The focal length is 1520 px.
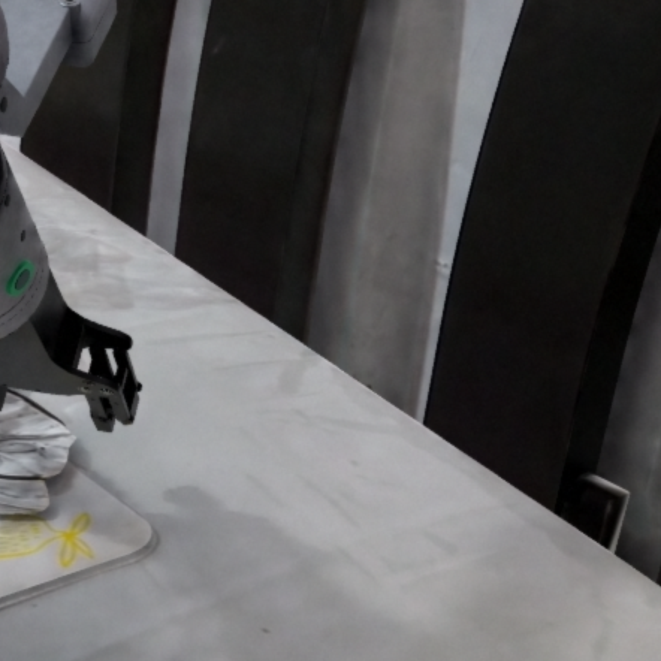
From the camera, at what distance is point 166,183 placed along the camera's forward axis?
131.0 cm

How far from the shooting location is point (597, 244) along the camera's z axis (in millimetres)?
883

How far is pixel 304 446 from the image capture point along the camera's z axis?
78.5 centimetres

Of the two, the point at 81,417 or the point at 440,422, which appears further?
the point at 440,422

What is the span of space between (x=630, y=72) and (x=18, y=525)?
0.430 metres

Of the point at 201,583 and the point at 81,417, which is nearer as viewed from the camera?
the point at 201,583

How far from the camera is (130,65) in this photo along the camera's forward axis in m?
1.144

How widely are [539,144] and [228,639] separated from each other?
1.335 feet

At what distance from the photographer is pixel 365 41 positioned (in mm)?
1112

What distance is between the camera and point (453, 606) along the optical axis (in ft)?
2.181

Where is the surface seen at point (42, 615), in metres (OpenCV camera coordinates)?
(-0.117, 0.116, 0.616)

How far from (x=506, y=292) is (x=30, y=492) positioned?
360 millimetres

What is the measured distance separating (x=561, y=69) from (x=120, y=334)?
1.222ft

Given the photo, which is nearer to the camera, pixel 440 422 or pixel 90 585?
pixel 90 585

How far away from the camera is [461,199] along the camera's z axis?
1.072 m

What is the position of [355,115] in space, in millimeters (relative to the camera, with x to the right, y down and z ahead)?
(18, -159, 1133)

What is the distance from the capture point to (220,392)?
830 mm

